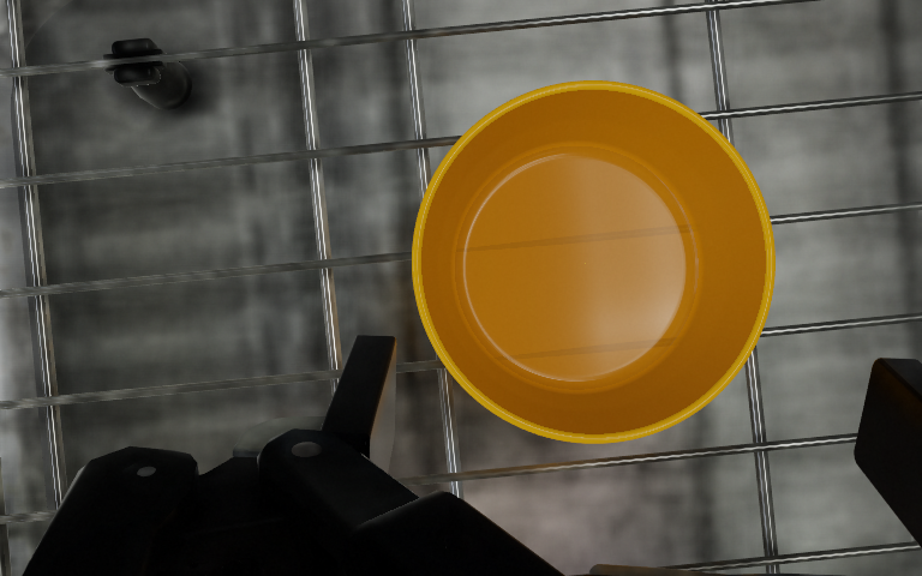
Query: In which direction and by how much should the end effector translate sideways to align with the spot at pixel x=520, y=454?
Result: left 15mm
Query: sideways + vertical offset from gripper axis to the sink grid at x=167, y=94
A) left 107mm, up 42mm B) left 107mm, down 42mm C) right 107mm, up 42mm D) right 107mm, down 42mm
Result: A
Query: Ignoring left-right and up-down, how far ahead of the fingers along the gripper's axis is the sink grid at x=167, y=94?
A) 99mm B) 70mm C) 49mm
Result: B
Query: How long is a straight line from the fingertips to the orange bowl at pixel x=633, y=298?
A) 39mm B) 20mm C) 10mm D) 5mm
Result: A
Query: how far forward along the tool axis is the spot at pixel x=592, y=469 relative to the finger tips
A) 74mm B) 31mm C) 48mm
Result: C
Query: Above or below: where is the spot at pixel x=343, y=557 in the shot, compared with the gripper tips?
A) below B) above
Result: A
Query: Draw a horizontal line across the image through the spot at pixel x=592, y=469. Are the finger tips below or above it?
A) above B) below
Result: A
